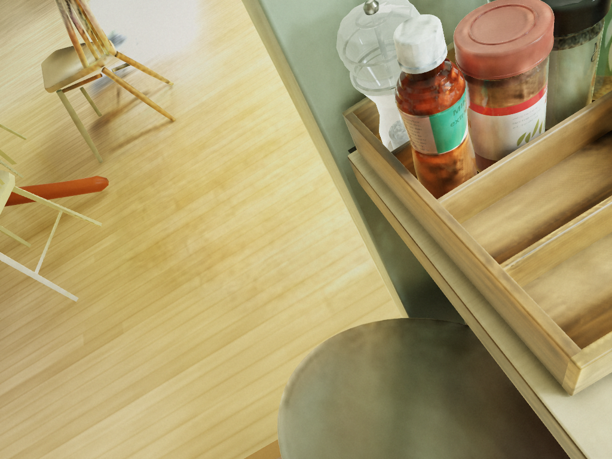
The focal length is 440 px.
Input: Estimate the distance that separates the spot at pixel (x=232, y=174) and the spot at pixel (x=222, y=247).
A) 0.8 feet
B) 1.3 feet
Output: B
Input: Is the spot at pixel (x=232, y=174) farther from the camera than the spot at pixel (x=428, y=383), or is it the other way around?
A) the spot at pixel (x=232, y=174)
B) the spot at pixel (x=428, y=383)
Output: A
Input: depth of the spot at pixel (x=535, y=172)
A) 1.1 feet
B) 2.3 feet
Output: A
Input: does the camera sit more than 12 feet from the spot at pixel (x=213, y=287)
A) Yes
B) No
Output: B
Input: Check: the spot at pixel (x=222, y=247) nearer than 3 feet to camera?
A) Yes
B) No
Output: B
